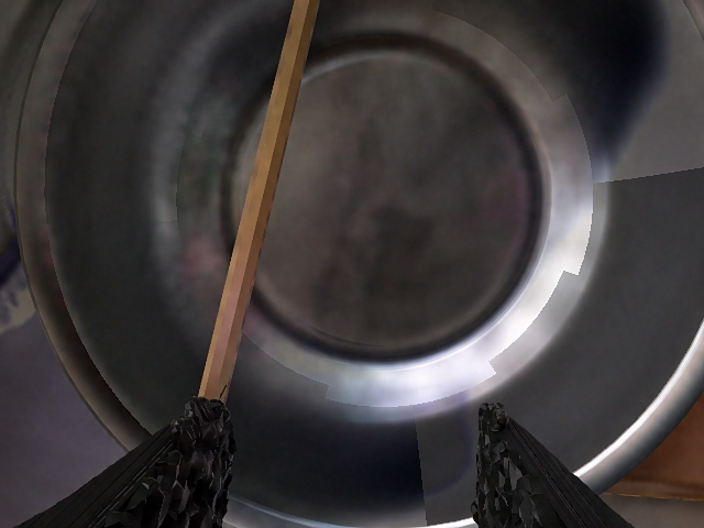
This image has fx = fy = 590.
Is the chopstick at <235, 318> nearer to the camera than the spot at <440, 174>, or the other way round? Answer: chopstick at <235, 318>
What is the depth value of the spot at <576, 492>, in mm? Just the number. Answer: 67
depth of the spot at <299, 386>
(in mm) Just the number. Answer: 217
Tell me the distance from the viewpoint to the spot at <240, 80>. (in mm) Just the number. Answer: 216
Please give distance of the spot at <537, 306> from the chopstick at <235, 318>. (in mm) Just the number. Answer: 112
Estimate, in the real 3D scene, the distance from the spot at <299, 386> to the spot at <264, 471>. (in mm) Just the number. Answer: 41
